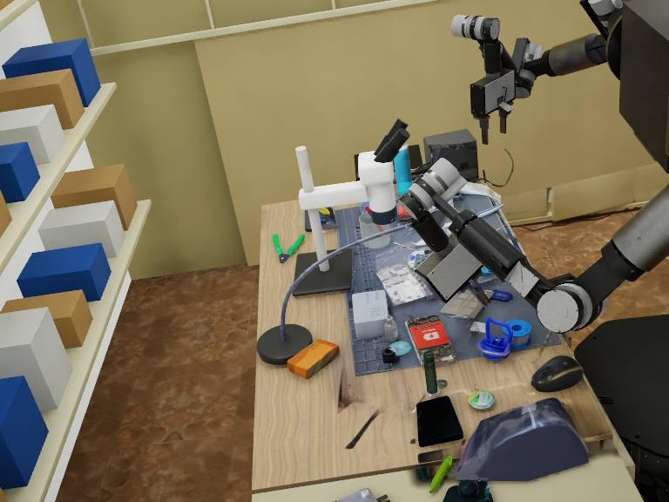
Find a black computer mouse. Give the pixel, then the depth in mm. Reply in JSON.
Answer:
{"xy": [566, 370], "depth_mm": 1441}

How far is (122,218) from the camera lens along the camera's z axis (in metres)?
2.698

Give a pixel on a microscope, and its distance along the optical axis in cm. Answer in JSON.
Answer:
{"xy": [378, 179], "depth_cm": 173.0}

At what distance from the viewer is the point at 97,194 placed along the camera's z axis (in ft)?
8.695

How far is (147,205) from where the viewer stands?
9.436 ft

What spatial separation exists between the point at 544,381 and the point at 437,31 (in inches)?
72.28

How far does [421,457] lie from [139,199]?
7.264 ft

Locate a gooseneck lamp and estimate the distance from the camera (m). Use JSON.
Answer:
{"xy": [277, 351], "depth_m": 1.636}

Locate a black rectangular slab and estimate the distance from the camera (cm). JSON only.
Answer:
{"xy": [442, 410], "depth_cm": 142.9}

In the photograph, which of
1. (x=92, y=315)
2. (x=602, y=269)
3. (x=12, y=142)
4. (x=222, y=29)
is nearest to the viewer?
(x=602, y=269)

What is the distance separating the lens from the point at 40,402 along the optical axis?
192.8 centimetres

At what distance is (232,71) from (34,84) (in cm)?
86.8

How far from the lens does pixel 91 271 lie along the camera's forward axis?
7.570ft

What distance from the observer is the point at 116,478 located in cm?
244.5

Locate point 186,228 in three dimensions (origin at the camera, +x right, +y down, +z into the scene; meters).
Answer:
(-0.624, -0.094, 3.350)

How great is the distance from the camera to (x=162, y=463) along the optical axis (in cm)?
247.1

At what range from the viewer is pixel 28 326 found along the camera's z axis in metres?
1.905

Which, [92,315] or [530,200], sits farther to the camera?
[530,200]

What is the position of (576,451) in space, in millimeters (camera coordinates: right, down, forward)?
(398, 329, 1303)

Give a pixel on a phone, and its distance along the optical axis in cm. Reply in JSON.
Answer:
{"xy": [422, 340], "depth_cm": 161.5}

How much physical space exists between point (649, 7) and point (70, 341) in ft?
5.366

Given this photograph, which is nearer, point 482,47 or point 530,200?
point 482,47
